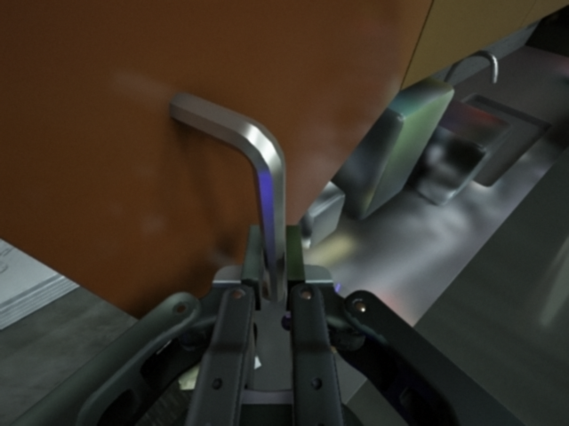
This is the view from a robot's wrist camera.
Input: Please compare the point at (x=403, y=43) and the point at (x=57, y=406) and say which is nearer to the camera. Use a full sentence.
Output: The nearer to the camera, of the point at (x=403, y=43) and the point at (x=57, y=406), is the point at (x=57, y=406).
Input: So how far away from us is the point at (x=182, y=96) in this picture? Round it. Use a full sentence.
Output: Along the camera's viewing axis, the point at (x=182, y=96) is 3 inches out.
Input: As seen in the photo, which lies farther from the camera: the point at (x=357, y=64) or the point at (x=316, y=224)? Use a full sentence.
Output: Out of the point at (x=357, y=64) and the point at (x=316, y=224), the one further from the camera is the point at (x=316, y=224).
